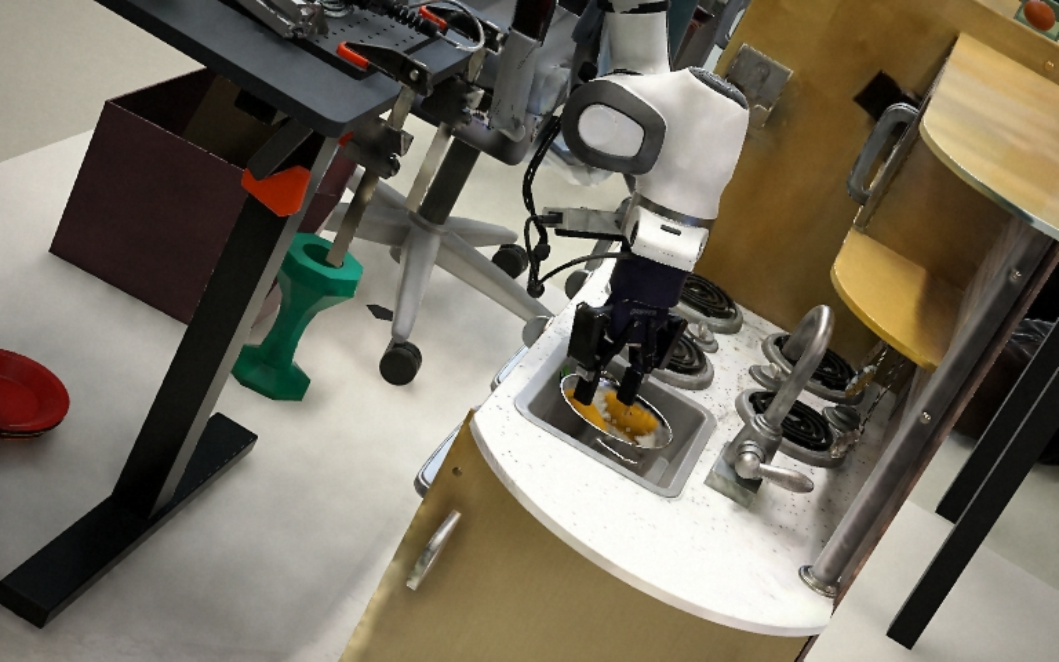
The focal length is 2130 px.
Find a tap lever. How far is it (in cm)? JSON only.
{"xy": [789, 477], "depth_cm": 208.5}
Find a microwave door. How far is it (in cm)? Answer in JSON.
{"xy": [906, 116], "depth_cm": 219.1}
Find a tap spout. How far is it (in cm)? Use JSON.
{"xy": [821, 331], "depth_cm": 209.7}
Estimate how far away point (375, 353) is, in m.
3.373
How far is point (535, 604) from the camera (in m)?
2.103
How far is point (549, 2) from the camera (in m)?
3.087
